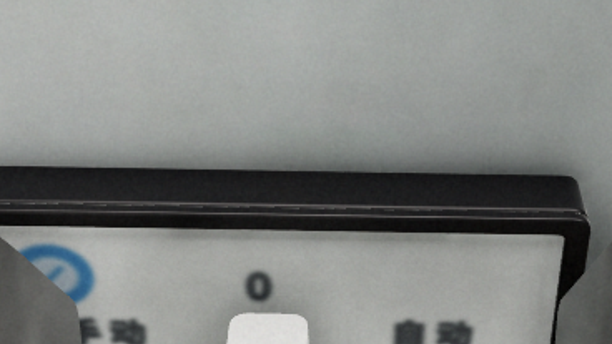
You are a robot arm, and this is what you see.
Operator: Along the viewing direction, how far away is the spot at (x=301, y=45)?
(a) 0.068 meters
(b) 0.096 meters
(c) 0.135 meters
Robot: b
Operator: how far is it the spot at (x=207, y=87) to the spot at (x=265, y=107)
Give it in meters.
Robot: 0.005 meters
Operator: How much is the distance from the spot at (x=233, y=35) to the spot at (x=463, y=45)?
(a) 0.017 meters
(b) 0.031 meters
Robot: a
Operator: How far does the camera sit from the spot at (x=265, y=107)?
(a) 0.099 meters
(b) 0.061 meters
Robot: a
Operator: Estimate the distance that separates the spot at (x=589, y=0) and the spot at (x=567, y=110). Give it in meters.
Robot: 0.009 meters
